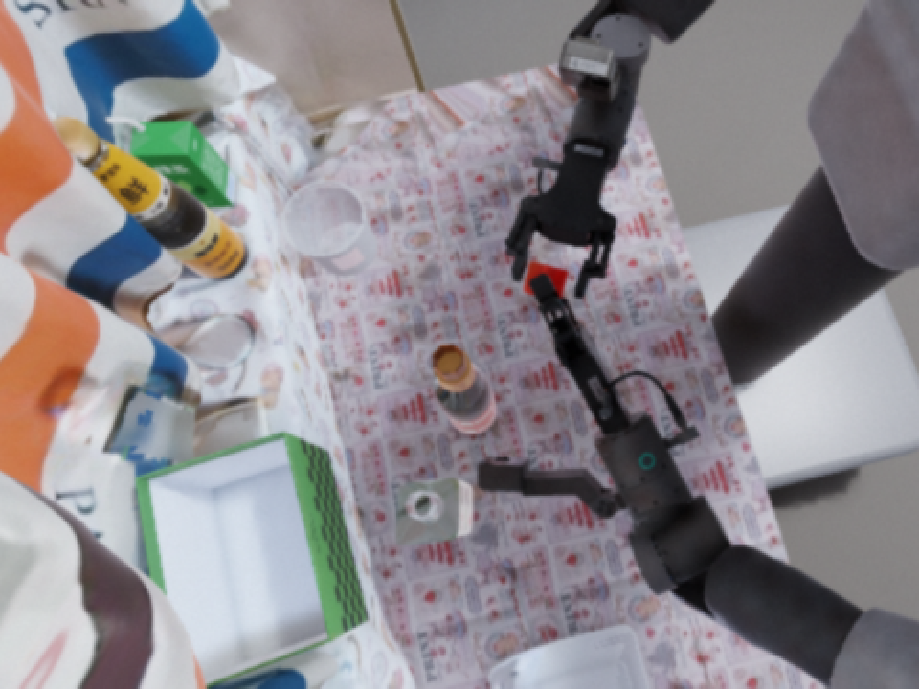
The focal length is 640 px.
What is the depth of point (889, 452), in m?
1.05
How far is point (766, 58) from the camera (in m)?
1.55
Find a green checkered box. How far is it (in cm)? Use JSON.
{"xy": [246, 567], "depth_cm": 64.4}
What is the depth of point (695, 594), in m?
0.58
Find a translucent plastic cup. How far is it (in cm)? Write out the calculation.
Position in the image: (322, 211)
Edge pixels: (291, 197), (374, 252)
Span in pixels = √((374 - 291)² + (252 - 197)²) = 100 px
True span ≈ 12.4 cm
Depth = focal length · true span / span in pixels = 640 · 12.4 / 100 = 79.4 cm
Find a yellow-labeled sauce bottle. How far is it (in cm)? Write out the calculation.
Position in the image: (140, 188)
Edge pixels: (145, 229), (181, 187)
Span in pixels = √((181 - 145)² + (229 - 187)²) = 55 px
True span ≈ 5.1 cm
Depth = focal length · true span / span in pixels = 640 · 5.1 / 55 = 59.3 cm
